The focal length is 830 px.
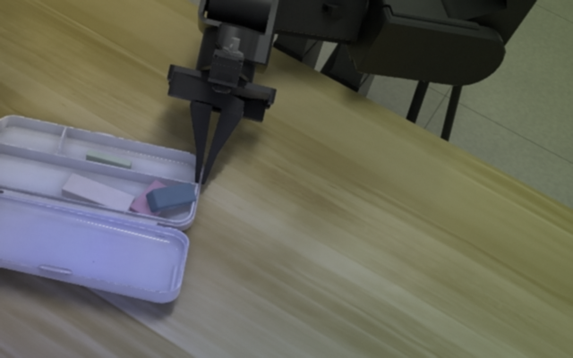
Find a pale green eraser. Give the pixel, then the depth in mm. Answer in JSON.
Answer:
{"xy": [93, 157], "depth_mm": 783}

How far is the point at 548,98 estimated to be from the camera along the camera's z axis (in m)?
2.250

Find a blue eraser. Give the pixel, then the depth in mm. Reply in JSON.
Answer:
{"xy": [183, 197], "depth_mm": 771}

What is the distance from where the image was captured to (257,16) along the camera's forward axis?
78.2 centimetres

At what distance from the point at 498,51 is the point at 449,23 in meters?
0.075

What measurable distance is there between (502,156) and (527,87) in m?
0.306

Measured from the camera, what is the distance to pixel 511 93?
7.306ft

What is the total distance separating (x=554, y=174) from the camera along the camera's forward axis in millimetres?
2056

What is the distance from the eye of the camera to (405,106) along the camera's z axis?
2.094 metres

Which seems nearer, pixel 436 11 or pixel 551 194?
pixel 436 11

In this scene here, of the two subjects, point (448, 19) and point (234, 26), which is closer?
point (234, 26)

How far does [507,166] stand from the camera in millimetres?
2038

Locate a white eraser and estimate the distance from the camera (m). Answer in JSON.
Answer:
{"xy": [74, 183], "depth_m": 0.764}

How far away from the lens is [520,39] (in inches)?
94.39

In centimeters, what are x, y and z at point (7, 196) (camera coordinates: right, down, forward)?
(-24.9, 1.6, 74.0)

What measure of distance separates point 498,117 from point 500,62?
4.137ft

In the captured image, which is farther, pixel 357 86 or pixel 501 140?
pixel 501 140

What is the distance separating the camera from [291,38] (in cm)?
119.7

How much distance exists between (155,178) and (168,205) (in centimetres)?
4.3

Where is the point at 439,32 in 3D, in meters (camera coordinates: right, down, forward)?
(0.160, -0.154, 0.870)
